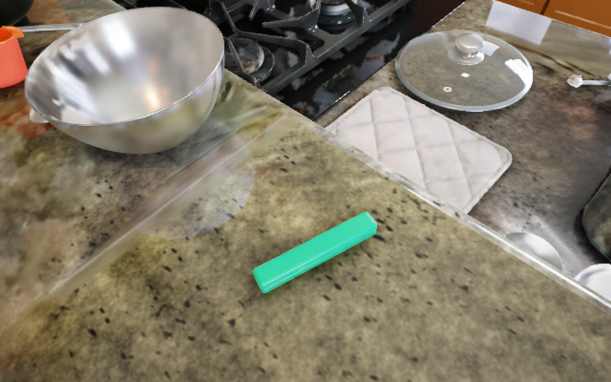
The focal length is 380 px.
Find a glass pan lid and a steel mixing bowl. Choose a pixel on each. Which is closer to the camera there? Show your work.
Glass pan lid: at (471, 82), depth: about 51.4 cm
Steel mixing bowl: at (159, 83), depth: about 29.6 cm
Comparison: 29.6 < 51.4
Answer: steel mixing bowl
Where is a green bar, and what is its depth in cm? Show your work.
Location: (324, 246)
Opposite edges: (256, 282), (374, 220)
Span in pixels = sqrt((374 - 256)^2 + (282 - 220)^2) = 133 px
Real span: about 7.4 cm
Depth = focal length * real span / span in pixels = 380 * 7.4 / 133 = 21.1 cm
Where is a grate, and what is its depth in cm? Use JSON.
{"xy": [364, 23], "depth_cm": 59.9}
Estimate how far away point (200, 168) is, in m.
0.26
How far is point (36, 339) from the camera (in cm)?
19.8
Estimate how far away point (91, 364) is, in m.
0.19
